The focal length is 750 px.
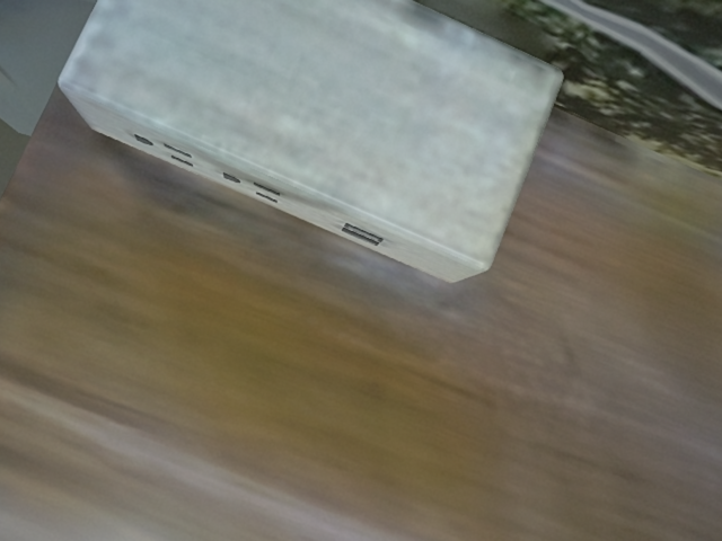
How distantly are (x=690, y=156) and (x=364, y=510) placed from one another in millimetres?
173

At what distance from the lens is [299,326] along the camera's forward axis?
268 mm

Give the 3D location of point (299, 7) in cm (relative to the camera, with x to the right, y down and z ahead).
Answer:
(-1.9, -8.0, 23.0)

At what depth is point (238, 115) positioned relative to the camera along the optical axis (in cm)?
22.4

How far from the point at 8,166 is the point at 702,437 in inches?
41.83

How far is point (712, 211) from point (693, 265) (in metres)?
0.02

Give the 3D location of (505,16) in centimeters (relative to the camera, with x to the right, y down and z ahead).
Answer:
(4.7, -8.2, 24.1)

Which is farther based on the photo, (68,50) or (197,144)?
(68,50)

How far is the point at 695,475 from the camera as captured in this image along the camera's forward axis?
0.921 feet

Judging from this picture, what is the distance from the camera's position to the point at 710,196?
0.29 metres

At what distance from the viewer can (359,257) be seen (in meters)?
0.27

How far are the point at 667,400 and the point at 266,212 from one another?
16.5 centimetres

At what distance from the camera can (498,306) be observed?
277 millimetres

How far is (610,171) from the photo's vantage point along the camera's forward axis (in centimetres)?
28.7

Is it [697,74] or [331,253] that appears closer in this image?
[697,74]

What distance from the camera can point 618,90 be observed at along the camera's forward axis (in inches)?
9.78

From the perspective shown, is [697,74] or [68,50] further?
[68,50]
